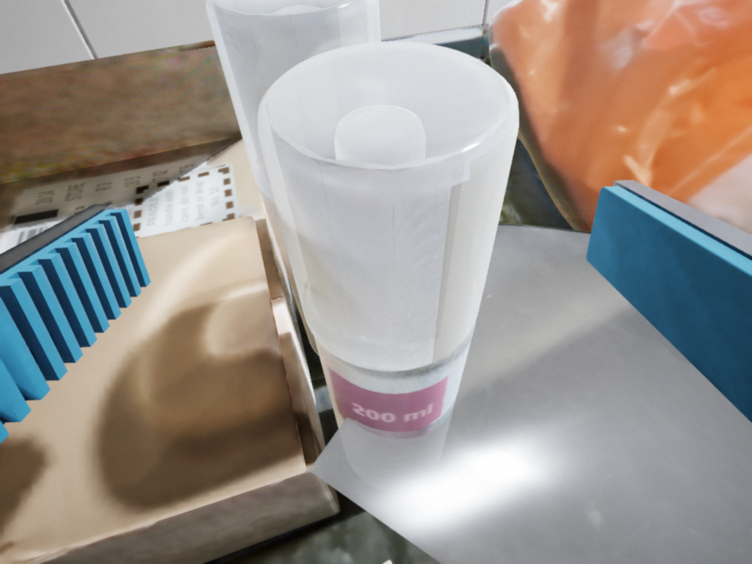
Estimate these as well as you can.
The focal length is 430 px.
Taken left-right from the claw, the white bottle @ [423, 385] is located 16 mm to the right.
To bring the tool in line with point [176, 327], nudge it left.
Measured from the fingertips, point [206, 70] is 160 mm away.
